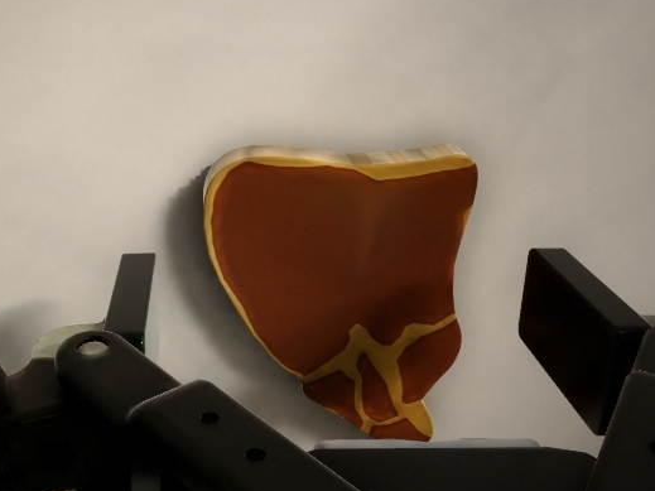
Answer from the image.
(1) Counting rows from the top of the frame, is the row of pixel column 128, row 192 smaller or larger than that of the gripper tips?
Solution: smaller
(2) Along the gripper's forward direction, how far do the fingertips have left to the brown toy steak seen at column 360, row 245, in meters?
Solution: 0.010 m
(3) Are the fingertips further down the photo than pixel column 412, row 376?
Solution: no
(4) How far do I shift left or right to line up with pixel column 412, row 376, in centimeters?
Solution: right: 2.4 cm
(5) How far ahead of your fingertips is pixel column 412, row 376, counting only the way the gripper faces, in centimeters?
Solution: 1.0 cm
